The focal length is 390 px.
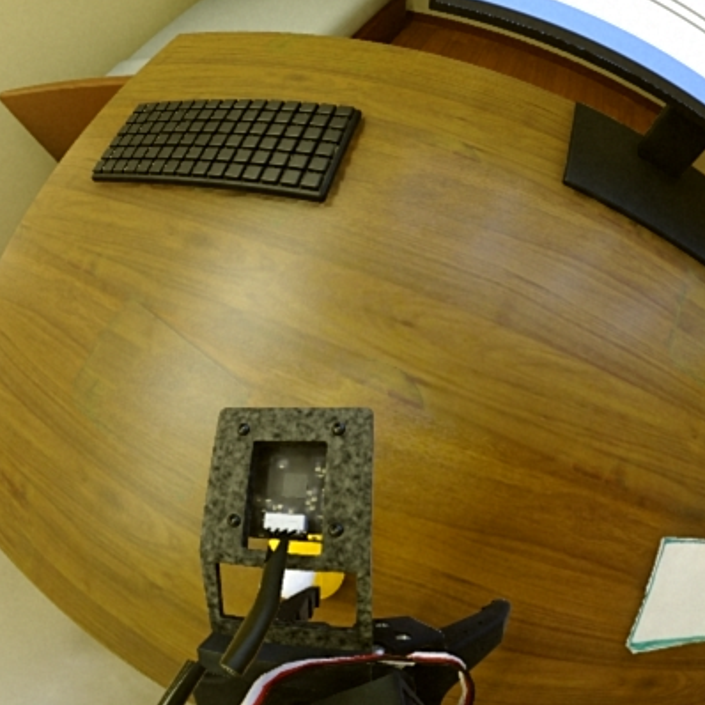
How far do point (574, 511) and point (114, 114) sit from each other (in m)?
0.675

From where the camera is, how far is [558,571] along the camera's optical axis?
22.9 centimetres

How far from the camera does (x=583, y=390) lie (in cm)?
26.2

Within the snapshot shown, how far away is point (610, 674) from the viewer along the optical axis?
195mm

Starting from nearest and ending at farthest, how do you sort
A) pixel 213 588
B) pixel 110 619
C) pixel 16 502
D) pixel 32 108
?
1. pixel 213 588
2. pixel 110 619
3. pixel 16 502
4. pixel 32 108

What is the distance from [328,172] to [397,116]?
11.1 cm

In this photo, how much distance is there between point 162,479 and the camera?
26.7 cm

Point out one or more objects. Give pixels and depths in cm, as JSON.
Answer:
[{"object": "keyboard", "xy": [185, 140], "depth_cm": 33.1}, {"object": "white paper sheet", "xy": [682, 571], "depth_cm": 21.0}]

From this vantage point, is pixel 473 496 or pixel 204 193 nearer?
pixel 473 496

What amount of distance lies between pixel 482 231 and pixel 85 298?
370 millimetres

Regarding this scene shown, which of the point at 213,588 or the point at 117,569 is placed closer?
the point at 213,588

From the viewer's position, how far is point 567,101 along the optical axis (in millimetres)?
342

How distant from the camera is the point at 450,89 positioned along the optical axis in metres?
0.350

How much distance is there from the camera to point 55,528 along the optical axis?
260 millimetres

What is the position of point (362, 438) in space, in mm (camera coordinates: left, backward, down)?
(-3, -105, 24)

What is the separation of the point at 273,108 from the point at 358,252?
0.616 feet

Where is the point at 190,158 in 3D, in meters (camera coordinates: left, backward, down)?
(0.159, -0.324, -0.188)

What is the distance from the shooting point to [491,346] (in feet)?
0.905
